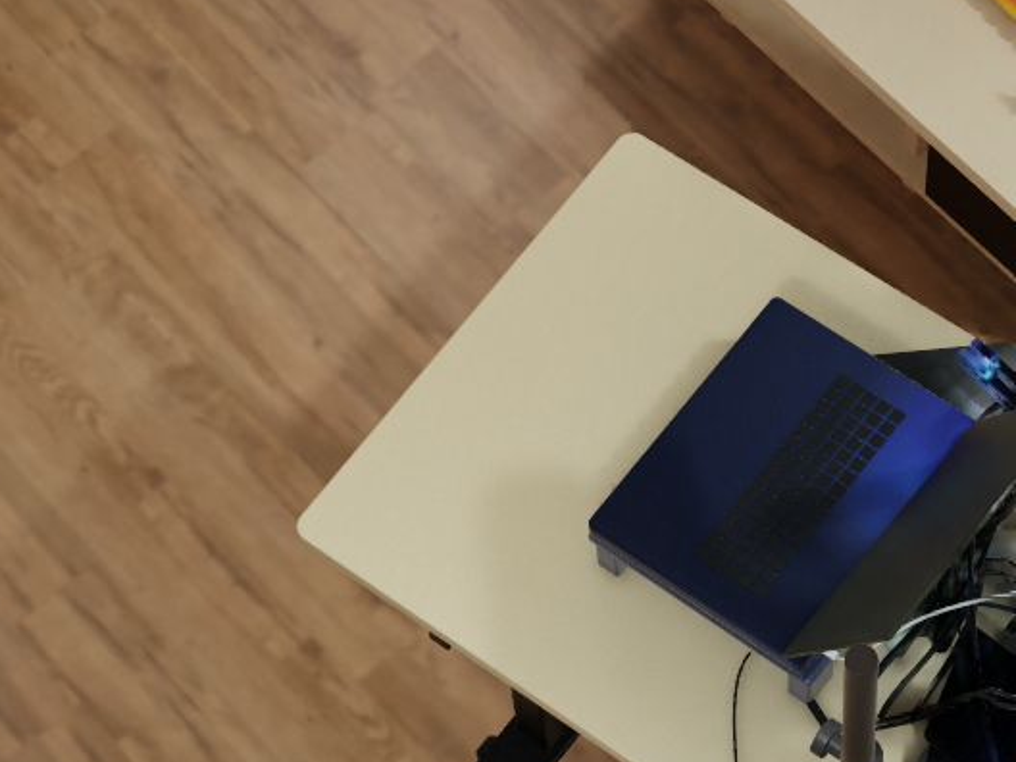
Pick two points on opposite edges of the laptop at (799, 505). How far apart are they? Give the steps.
True size ≈ 37.1 cm
Endpoints: (711, 615), (905, 375)
Apparent size = √((905 − 711)² + (615 − 375)²) = 309 px
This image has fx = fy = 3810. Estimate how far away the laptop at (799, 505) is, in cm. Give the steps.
Distance from the camera = focal length × true size ÷ apparent size = 3810 × 37.1 ÷ 309 = 457.4 cm
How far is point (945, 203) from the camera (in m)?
5.345
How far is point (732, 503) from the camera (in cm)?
434.0
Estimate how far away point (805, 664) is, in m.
4.258
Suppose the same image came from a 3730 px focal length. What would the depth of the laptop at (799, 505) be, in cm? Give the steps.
Distance from the camera = focal length × true size ÷ apparent size = 3730 × 37.1 ÷ 309 = 447.8 cm
